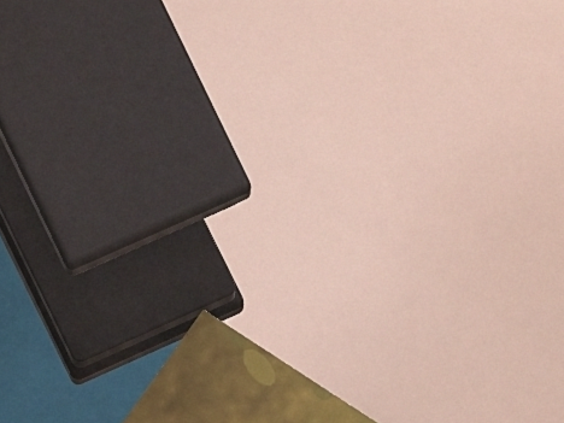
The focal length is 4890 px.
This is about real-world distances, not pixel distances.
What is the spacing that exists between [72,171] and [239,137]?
82.5 centimetres

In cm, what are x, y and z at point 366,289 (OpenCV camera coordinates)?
(2.4, 2.2, 138.3)

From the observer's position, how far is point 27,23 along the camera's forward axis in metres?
0.576

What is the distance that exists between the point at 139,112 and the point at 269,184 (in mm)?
818

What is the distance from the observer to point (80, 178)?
0.572 meters

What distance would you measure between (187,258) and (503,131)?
78.9 cm

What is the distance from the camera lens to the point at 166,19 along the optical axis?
57.7 cm

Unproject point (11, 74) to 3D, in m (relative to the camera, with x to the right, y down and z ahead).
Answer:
(-0.032, -0.016, 0.574)

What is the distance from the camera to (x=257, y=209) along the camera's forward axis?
4.559 feet

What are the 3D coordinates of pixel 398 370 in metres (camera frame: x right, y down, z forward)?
(0.033, 0.045, 1.375)

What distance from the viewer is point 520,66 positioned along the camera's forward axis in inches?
55.33

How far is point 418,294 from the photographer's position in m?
1.382

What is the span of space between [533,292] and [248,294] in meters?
0.080

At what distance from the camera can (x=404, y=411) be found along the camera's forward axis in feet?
4.498

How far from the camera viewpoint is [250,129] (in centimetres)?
139.7

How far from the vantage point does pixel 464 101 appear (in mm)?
1402

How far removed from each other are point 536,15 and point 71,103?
2.768 ft
